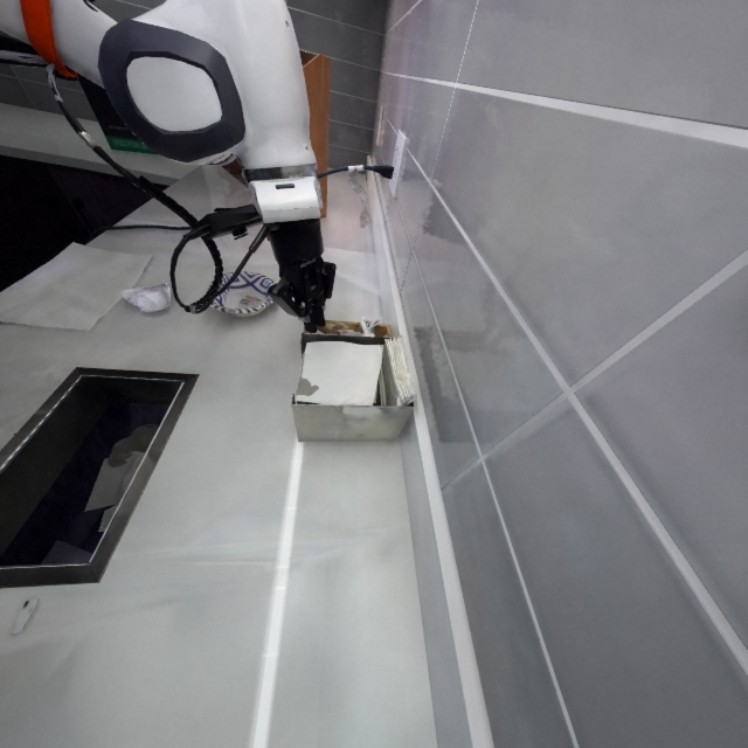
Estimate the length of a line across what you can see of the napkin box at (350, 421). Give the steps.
Real span ≈ 16.3 cm
Edges: (293, 417), (403, 425)
Apparent span = sqrt((403 - 293)^2 + (425 - 417)^2) = 110 px
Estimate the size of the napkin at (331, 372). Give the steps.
Real span ≈ 11.3 cm
Edges: (302, 370), (378, 376)
Apparent span = sqrt((378 - 302)^2 + (376 - 370)^2) = 76 px
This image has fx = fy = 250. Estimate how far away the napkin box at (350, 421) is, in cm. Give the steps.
Depth = focal length * real span / apparent span = 250 * 16.3 / 110 = 37.0 cm
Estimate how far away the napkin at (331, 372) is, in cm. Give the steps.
Depth = focal length * real span / apparent span = 250 * 11.3 / 76 = 37.2 cm
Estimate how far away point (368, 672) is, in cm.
26.5
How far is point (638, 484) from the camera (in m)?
0.107
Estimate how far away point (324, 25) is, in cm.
109.9
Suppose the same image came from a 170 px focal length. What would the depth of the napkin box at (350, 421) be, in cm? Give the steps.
Depth = focal length * real span / apparent span = 170 * 16.3 / 110 = 25.2 cm
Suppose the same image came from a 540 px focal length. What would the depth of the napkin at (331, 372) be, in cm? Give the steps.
Depth = focal length * real span / apparent span = 540 * 11.3 / 76 = 80.3 cm
